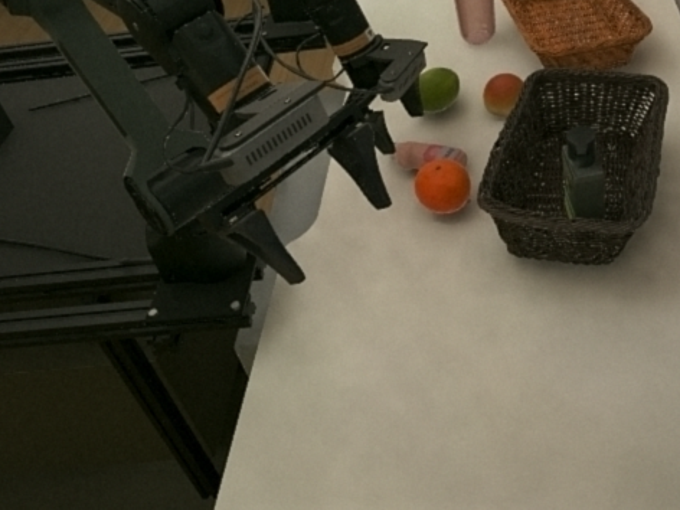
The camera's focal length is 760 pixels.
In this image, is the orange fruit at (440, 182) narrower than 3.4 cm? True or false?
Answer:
False
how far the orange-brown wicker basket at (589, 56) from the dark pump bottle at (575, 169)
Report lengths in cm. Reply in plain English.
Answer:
About 37.1 cm.
